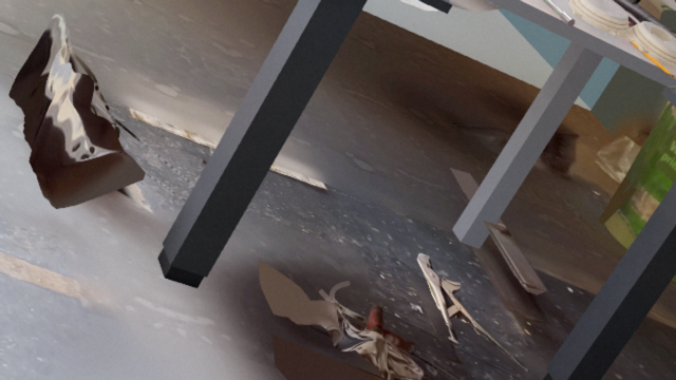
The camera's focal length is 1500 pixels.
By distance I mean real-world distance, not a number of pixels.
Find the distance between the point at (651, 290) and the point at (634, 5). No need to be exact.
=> 52 cm
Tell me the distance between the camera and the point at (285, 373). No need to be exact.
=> 172 cm
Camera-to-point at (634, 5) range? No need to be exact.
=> 235 cm
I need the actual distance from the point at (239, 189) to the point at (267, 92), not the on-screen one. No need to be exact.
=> 13 cm
